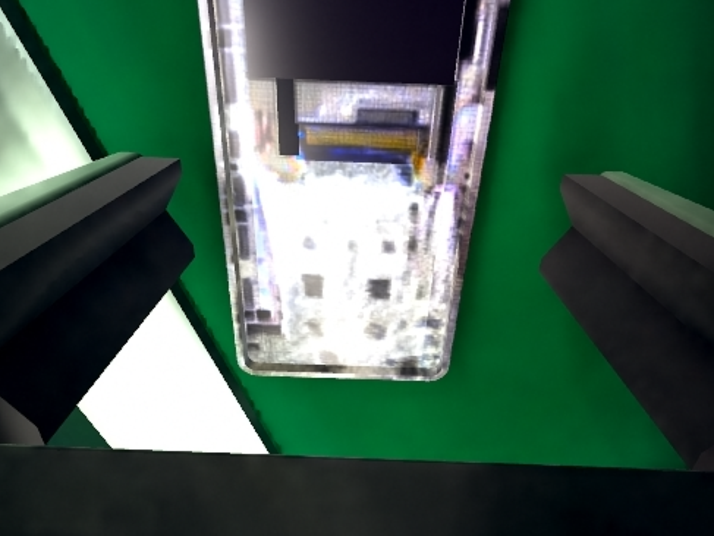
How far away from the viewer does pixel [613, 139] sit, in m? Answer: 0.101 m
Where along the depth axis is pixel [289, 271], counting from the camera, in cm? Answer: 10.8 cm
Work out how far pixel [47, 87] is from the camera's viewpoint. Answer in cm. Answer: 9.2 cm
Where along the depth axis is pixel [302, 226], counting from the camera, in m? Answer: 0.102 m
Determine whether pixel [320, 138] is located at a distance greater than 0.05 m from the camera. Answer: yep
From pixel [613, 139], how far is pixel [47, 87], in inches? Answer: 5.0 in
